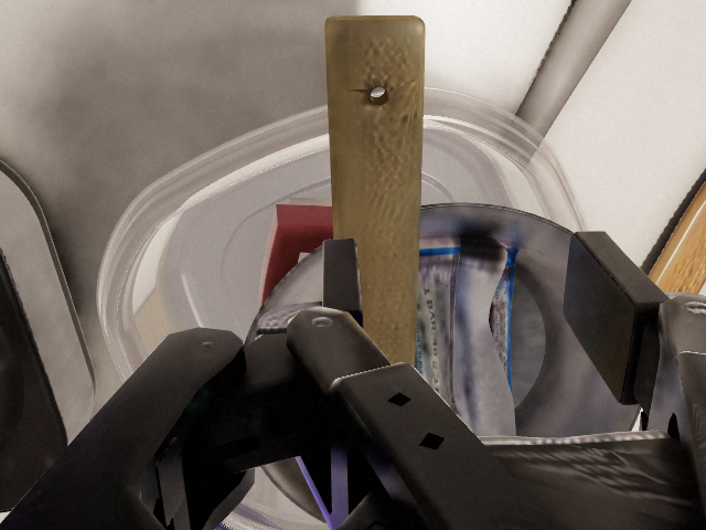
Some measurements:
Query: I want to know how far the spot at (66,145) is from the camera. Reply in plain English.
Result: Close to 0.270 m.
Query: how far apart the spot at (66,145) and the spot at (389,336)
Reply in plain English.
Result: Straight line: 0.143 m.
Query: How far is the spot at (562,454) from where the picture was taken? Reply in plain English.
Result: That's 0.094 m.
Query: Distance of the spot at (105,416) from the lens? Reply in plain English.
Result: Its depth is about 0.097 m.
